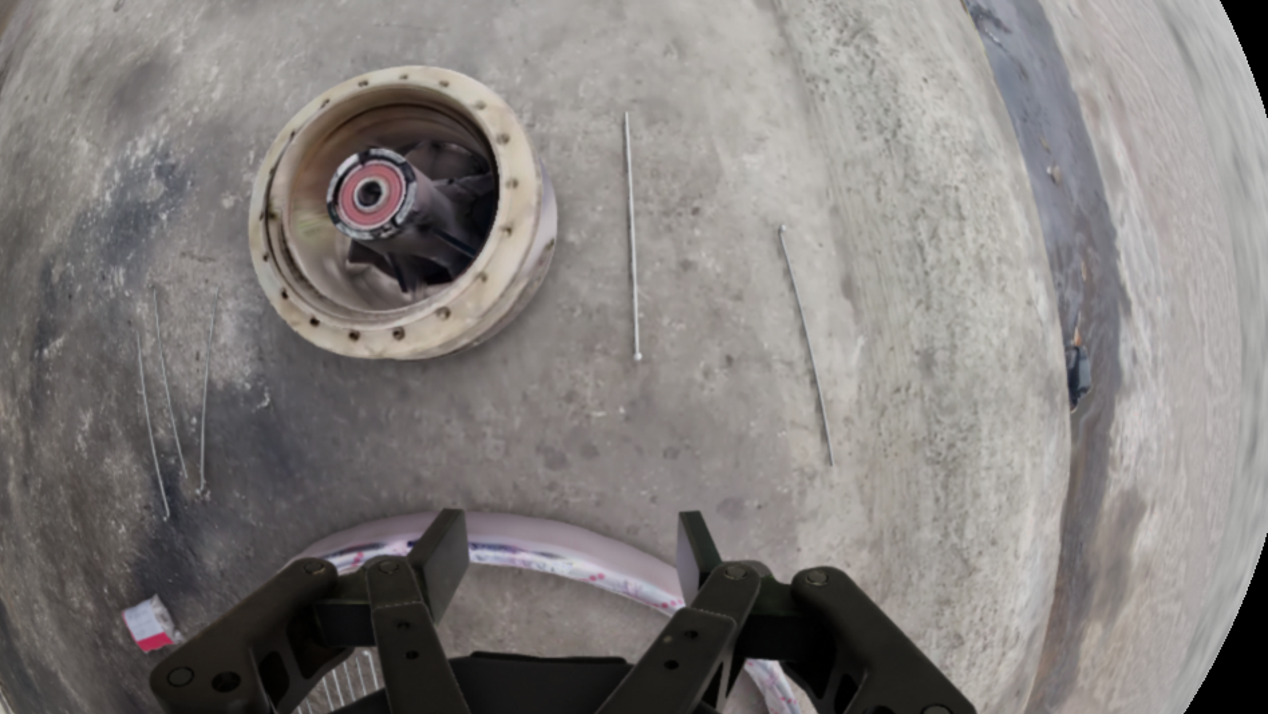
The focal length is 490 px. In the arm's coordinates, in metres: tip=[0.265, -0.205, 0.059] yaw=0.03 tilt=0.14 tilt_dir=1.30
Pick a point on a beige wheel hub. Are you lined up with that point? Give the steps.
Beige wheel hub: at (430, 194)
Spot straight below the gripper: (579, 451)
Error right in the image ≈ -0.072 m
Error up in the image ≈ 0.139 m
Image right, in the arm's axes = (cos(yaw), sin(yaw)) = (cos(0.03), sin(0.03)) = (1.000, 0.030)
Image up, in the arm's axes = (-sin(yaw), cos(yaw)) = (-0.030, 1.000)
Move = error right · image right + error up · image up = -0.072 · (1.000, 0.030) + 0.139 · (-0.030, 1.000) = (-0.076, 0.137) m
Goal = tip + move = (0.265, -0.205) + (-0.076, 0.137) = (0.189, -0.068) m
Distance to move = √((-0.076)² + 0.137²) = 0.157 m
Lined up (within 0.02 m)? 0.157 ≥ 0.02, so no
